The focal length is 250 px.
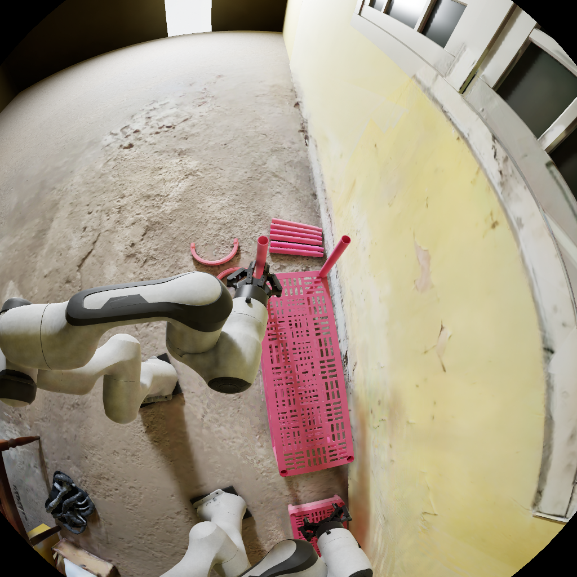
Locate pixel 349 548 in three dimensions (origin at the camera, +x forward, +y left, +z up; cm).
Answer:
(31.0, -12.8, -54.3)

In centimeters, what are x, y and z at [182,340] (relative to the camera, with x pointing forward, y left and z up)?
(35.5, 16.2, -8.0)

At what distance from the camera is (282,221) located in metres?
1.159

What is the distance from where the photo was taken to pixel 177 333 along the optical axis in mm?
348

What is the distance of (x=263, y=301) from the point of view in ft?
1.685

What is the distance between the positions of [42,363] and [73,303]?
119 millimetres

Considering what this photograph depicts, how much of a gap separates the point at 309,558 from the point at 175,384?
30.49 inches

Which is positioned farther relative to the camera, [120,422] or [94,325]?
[120,422]

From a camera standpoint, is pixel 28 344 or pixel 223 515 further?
pixel 223 515

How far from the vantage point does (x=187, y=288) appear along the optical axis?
1.076ft

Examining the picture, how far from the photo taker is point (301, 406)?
651 millimetres

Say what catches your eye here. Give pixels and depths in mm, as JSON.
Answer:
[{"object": "pink tube", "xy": [330, 263], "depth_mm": 690}]

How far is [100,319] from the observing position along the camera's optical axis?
26.7 centimetres

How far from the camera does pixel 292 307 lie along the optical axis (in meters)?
0.741

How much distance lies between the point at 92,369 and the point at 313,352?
1.962 ft

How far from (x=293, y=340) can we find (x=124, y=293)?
499 mm

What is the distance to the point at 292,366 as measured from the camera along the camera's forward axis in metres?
0.685

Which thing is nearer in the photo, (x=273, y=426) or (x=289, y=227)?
(x=273, y=426)
